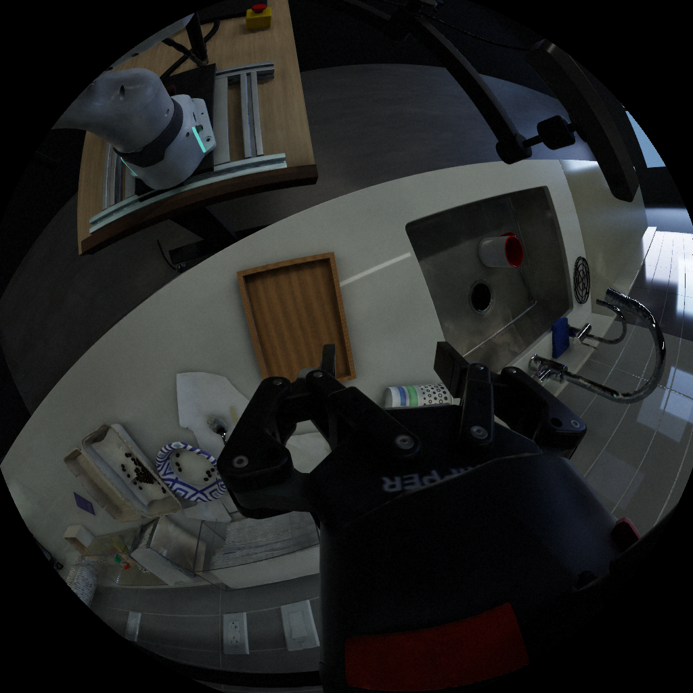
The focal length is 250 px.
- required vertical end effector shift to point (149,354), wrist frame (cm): 7.9 down
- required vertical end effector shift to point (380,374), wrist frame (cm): 15.8 down
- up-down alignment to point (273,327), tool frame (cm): 5.3 down
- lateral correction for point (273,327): left
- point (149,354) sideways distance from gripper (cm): 36.3 left
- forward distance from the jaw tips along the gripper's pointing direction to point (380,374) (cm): 24.9
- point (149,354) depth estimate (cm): 34.7
